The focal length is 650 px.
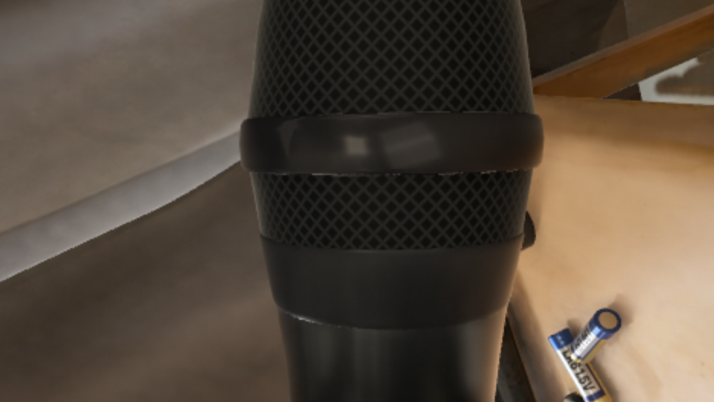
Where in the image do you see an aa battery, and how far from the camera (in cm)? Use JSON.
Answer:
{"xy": [582, 373], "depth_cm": 38.4}

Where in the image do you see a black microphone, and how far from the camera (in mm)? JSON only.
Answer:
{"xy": [376, 180], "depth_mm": 90}

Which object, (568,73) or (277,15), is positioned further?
(568,73)

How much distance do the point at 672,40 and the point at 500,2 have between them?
0.630 meters

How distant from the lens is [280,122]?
9.4 cm

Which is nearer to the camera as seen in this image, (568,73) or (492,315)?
(492,315)

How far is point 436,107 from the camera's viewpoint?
0.089 meters

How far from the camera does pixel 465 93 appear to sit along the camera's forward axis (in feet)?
0.298

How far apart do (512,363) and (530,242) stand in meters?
0.111

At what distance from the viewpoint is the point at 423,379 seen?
98 mm

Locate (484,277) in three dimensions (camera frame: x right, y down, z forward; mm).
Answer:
(19, 12, 98)

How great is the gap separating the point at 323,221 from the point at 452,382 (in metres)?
0.033

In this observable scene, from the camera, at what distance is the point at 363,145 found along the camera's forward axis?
0.088 metres

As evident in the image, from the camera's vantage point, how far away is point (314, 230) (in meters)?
0.095

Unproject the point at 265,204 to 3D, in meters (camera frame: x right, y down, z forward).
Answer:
(-0.014, 0.001, 0.102)

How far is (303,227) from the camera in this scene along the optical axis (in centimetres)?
9.6

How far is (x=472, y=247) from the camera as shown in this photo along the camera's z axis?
0.311 ft
